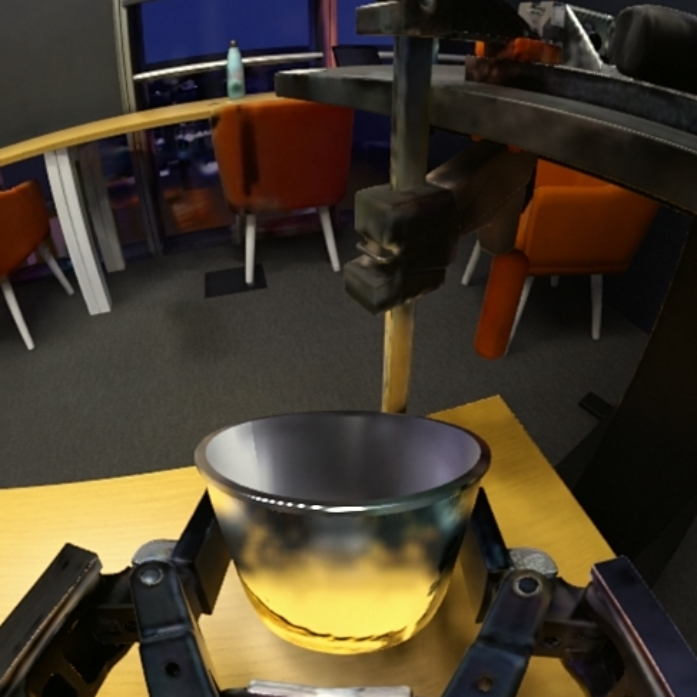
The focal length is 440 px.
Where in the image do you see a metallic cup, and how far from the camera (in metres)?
[345, 578], 0.085 metres

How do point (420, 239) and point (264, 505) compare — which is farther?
point (420, 239)

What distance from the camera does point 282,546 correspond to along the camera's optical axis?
0.085 metres

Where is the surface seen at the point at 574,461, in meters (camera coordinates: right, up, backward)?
(0.517, -0.272, -0.893)

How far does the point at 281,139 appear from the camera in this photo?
136.8cm

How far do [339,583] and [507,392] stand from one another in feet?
4.200

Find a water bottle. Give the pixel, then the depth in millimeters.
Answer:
[239, 80], 1483 millimeters

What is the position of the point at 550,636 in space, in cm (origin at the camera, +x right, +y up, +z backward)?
(4.4, -6.7, -7.7)

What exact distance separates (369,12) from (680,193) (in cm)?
10.9

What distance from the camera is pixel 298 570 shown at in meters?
0.086

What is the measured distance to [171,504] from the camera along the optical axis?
0.199m

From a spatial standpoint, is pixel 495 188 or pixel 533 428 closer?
pixel 495 188

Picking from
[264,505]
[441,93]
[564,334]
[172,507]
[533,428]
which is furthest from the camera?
[564,334]

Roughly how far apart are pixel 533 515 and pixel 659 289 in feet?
5.282

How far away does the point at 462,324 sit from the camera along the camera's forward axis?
154.8 centimetres

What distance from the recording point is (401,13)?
110mm

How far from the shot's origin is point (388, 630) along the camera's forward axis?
0.093 meters

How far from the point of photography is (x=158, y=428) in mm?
1183

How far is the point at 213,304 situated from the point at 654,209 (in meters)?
1.632
